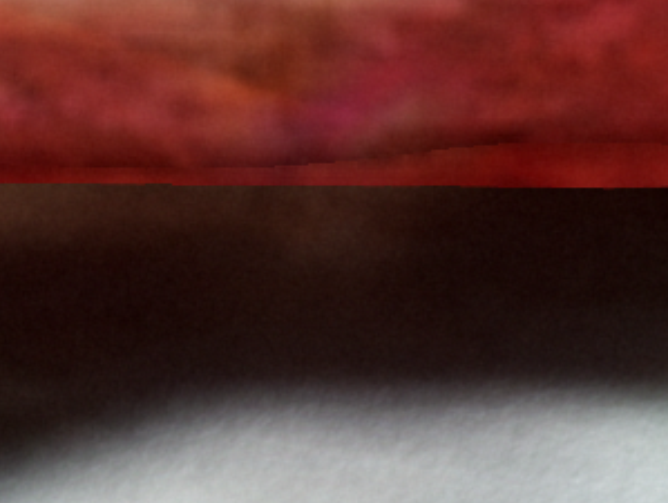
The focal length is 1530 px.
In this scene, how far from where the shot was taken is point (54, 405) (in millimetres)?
216

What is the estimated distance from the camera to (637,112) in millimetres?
220

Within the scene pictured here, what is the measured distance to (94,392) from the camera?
21.6cm

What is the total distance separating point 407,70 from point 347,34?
0.013 meters

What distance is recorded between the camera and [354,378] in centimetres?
21.1

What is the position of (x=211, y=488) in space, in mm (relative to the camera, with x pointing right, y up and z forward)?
(-17, -32, 208)

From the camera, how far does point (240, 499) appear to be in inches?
8.14

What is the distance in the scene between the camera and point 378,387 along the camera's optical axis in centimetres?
21.0

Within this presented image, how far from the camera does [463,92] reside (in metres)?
0.220

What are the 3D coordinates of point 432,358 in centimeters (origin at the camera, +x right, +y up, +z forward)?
(1.4, -1.5, 21.1)

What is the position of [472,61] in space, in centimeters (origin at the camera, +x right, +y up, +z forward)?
(1.9, 2.6, 21.3)

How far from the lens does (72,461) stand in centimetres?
21.3

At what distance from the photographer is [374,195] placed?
22.5 cm

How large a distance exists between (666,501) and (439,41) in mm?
69
